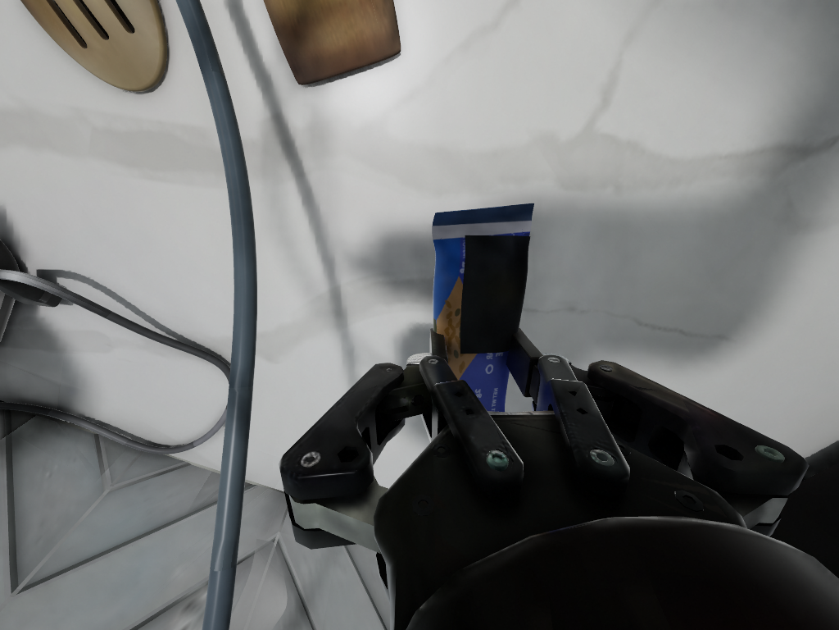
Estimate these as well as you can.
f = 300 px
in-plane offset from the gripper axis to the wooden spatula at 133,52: left 17.1 cm, then up 14.5 cm
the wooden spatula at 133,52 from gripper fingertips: 22.6 cm
